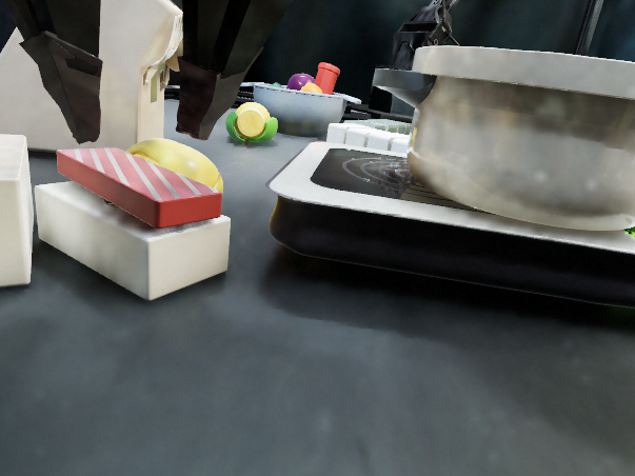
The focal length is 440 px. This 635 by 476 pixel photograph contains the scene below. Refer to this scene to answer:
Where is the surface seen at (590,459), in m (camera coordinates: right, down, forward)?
(0.065, 0.053, 0.103)

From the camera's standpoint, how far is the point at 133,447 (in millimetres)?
91

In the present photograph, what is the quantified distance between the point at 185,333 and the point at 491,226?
109 mm

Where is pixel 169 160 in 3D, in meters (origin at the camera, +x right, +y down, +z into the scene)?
(-0.069, -0.036, 0.204)

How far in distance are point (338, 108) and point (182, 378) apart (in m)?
0.465

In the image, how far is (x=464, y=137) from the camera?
15.9cm

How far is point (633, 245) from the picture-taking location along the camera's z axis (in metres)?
0.155

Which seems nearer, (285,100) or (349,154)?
(349,154)

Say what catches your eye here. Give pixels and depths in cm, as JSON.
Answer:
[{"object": "red striped block", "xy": [93, 172], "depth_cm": 15.6}, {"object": "round container", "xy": [606, 144], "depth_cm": 14.0}]

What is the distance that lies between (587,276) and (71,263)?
188 mm

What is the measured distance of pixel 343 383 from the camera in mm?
117

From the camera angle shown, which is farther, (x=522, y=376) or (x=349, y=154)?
(x=349, y=154)

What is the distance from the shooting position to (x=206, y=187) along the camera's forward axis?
15.2cm

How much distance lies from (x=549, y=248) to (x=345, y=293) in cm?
7.5

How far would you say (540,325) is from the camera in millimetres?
162

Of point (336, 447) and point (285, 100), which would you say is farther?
point (285, 100)

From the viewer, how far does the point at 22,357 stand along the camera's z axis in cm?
11.1

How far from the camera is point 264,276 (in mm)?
171
